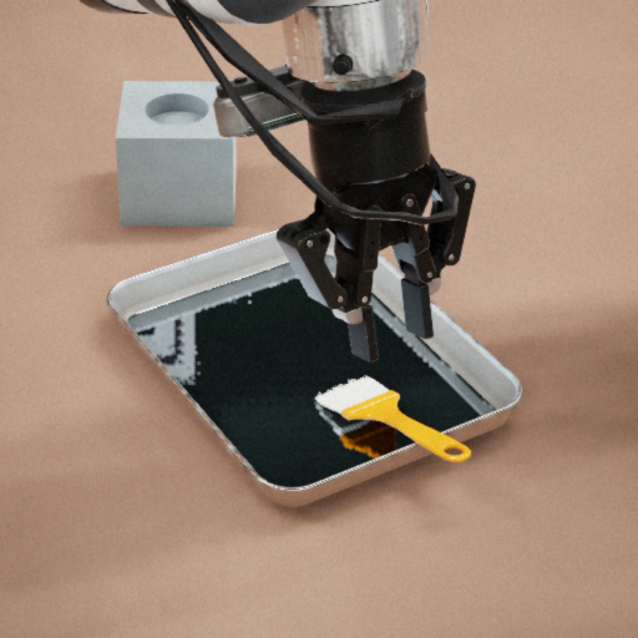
the surface at <329, 34> depth value: 103 cm
distance from the surface at <70, 30> to the brush located at <347, 399>: 61 cm
the surface at <479, 269> z-depth: 136 cm
distance camera to the brush located at <347, 399>: 121 cm
